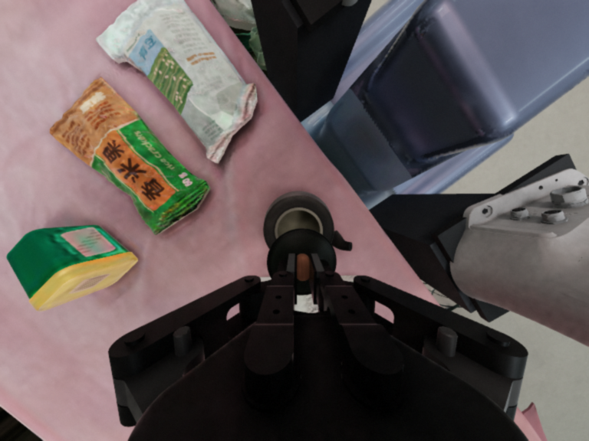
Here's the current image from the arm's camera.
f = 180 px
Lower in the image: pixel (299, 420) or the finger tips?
pixel (299, 420)

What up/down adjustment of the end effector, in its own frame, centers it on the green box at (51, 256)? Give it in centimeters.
down: 1.0

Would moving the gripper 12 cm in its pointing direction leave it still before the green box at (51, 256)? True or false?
false

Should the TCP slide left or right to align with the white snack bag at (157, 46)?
left

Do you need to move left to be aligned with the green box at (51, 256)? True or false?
true

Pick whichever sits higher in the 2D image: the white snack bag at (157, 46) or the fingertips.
the white snack bag at (157, 46)

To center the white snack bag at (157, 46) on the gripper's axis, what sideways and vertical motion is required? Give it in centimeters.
left: 16.9, then up: 23.2

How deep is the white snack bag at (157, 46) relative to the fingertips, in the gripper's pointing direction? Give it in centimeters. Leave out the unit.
10.5

